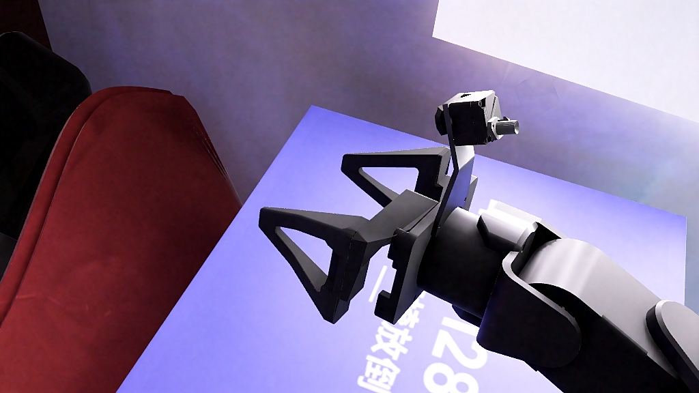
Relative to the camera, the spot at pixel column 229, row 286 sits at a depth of 0.707 m.
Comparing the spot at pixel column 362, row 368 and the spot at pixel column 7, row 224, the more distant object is the spot at pixel column 7, row 224.
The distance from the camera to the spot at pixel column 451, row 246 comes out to 0.398 m.
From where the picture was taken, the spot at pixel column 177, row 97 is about 1.144 m away.
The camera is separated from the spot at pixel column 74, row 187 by 0.978 m.
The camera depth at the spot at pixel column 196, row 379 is 0.632 m.
